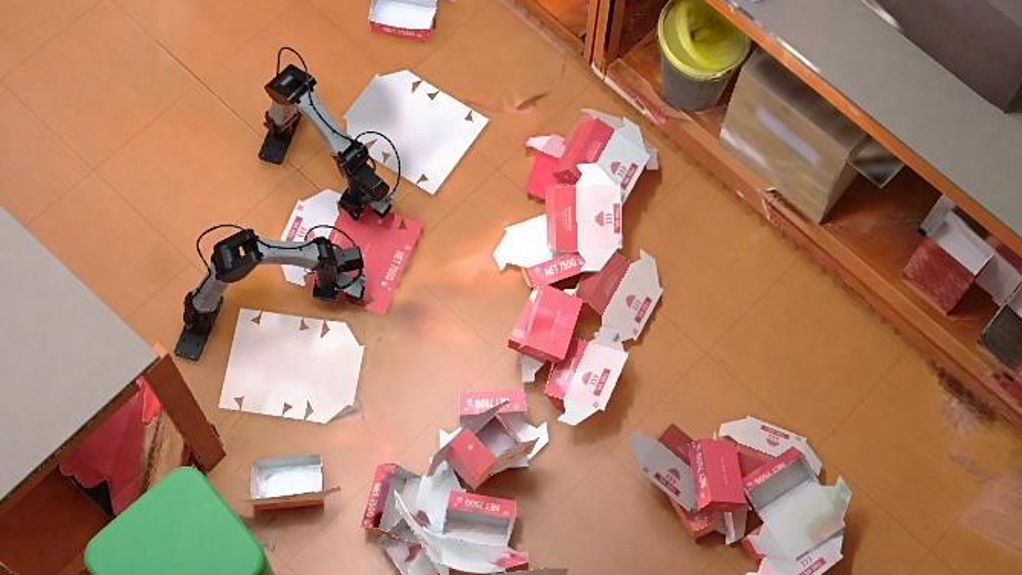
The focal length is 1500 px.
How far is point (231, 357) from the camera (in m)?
4.051
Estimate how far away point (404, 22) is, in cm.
441.8
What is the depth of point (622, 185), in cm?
409.3
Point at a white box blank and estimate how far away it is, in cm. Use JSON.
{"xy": [440, 135], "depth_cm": 430.5}
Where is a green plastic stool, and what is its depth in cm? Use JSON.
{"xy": [219, 572], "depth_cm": 308.1}
